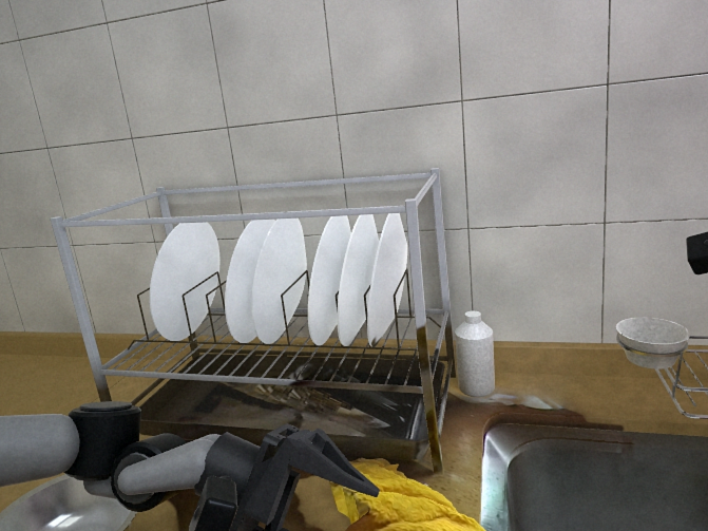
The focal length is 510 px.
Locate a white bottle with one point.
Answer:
(477, 355)

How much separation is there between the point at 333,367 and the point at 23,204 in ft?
2.407

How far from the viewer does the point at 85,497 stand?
0.649 meters

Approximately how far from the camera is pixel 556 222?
2.603 feet

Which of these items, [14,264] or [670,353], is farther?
[14,264]

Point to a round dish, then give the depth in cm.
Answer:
(629,332), 62.0 cm

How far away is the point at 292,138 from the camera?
85.8cm

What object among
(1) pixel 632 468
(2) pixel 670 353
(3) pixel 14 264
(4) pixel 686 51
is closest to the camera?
(2) pixel 670 353

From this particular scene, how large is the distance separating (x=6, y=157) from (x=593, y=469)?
120.0 cm

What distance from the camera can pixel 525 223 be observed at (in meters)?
0.805

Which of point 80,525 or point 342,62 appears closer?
point 80,525

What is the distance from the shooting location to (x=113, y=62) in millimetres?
898

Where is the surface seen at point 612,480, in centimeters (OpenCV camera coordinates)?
(36.6, 30.5, 74.2)

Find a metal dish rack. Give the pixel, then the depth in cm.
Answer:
(61, 223), 69.7 cm

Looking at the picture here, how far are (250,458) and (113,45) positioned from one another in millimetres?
788

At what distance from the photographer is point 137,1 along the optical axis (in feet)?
2.793

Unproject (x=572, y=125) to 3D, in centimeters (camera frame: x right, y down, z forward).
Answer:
(31.8, -20.4, 74.5)

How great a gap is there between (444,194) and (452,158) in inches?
2.29

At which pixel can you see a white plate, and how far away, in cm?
(383, 275), 65.0 cm

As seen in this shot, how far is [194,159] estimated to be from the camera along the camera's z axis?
3.010 ft

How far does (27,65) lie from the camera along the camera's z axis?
3.100ft
